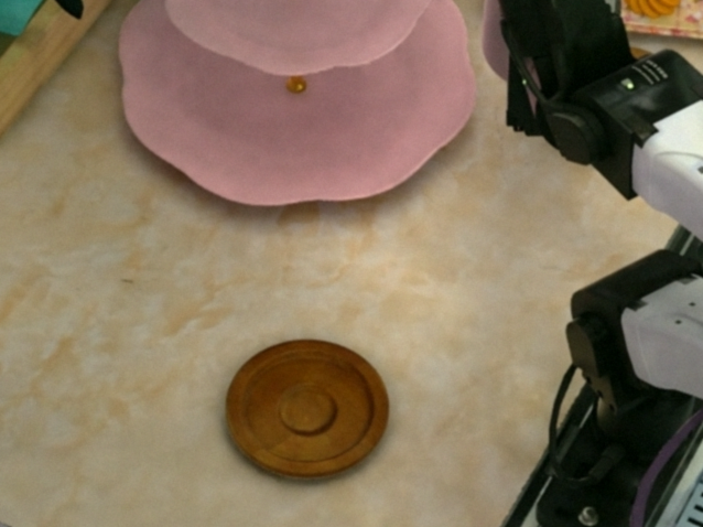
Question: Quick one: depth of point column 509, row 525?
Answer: 1.91 m, roughly.

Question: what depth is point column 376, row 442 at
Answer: Close to 1.92 m.

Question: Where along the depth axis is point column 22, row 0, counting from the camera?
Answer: Point column 22, row 0 sits about 2.11 m away.

